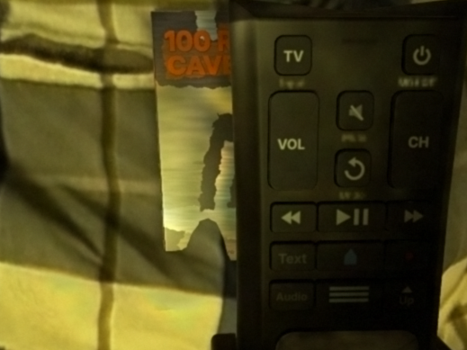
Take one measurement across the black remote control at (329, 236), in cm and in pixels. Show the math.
Real span: about 4.7 cm
Endpoints: (235, 237), (446, 236)
Span in the image = sqrt((446 - 235)^2 + (237 - 236)^2) = 211 px
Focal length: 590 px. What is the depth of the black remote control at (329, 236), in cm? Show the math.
Depth = focal length * real span / span in the image = 590 * 4.7 / 211 = 13.1 cm
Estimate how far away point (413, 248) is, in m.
0.13
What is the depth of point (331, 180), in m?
0.13
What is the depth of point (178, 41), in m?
0.39
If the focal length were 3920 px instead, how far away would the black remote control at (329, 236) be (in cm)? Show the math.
Depth = focal length * real span / span in the image = 3920 * 4.7 / 211 = 87.3 cm
